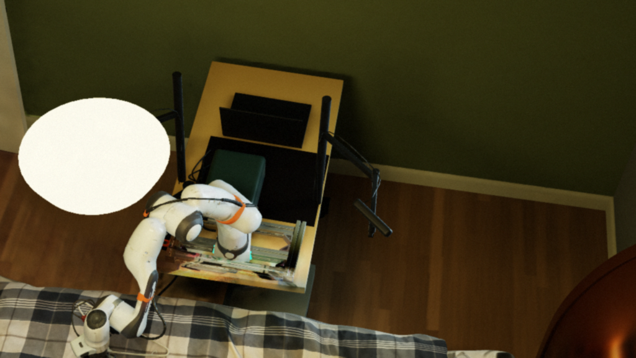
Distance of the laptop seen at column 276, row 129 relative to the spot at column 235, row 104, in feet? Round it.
Around 1 foot
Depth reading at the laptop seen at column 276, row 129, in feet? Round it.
Around 15 feet
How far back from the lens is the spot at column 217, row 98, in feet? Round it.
Around 16 feet
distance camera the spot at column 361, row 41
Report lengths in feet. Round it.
Around 16 feet
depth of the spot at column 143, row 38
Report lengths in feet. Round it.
Around 17 feet
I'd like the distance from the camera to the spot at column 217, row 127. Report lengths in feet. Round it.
Around 16 feet
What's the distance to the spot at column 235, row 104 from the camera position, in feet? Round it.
Around 16 feet
